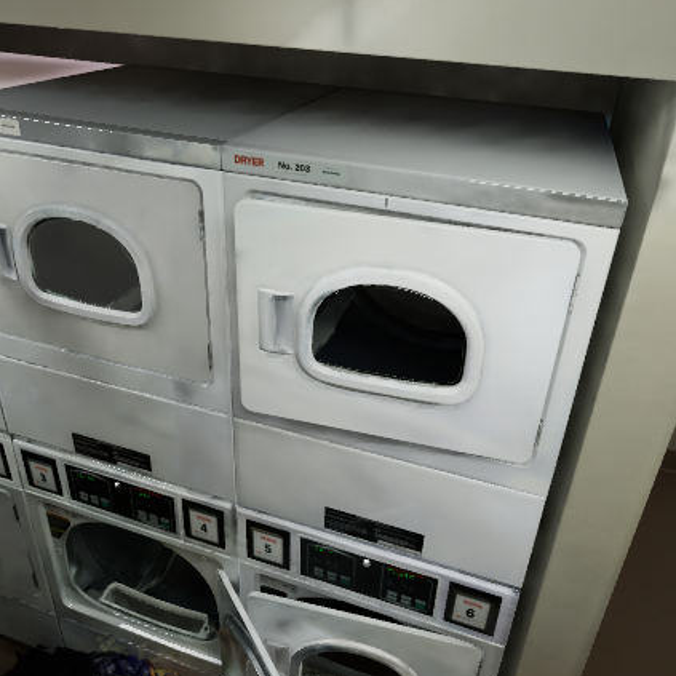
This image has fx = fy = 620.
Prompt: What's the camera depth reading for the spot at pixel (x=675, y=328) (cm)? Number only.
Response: 96.9

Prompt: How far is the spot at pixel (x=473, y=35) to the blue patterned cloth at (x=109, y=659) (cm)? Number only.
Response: 212.2

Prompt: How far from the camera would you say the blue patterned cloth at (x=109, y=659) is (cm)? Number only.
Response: 208.1

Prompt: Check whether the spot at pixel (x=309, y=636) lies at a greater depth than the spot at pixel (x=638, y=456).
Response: yes

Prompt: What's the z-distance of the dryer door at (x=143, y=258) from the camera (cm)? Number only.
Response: 124.9

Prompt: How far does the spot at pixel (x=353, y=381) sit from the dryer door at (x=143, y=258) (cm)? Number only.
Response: 49.6

